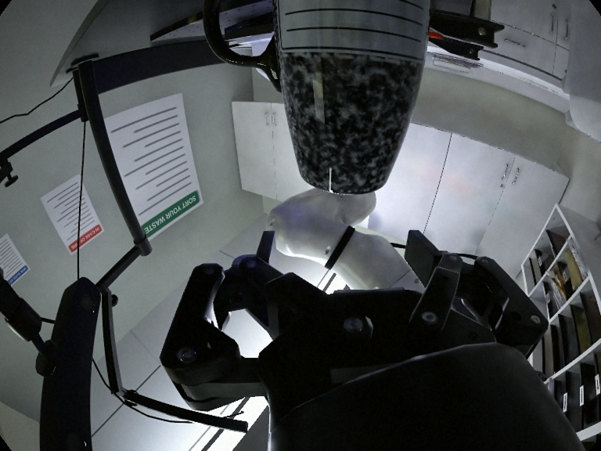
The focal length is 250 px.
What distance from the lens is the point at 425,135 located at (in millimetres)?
1380

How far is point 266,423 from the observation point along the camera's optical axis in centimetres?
91.7

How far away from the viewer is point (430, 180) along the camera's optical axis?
4.981 ft

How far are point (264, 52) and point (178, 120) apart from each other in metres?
1.882

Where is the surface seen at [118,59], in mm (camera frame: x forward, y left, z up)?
(405, 441, 403)

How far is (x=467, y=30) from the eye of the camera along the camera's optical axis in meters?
0.144

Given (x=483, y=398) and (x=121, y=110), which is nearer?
(x=483, y=398)

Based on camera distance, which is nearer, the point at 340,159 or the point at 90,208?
the point at 340,159

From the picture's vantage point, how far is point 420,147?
56.72 inches

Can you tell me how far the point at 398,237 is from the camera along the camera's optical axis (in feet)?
6.217

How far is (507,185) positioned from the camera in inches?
47.99

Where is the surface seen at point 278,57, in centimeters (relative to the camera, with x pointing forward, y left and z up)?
(11.1, 1.2, 8.7)

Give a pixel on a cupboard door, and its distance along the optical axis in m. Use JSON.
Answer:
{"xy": [459, 230], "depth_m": 1.573}

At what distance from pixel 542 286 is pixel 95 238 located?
2559 mm

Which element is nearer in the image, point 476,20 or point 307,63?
point 307,63

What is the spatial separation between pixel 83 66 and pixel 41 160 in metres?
1.179

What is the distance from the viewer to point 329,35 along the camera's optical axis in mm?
83

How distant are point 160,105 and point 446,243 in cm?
230.9
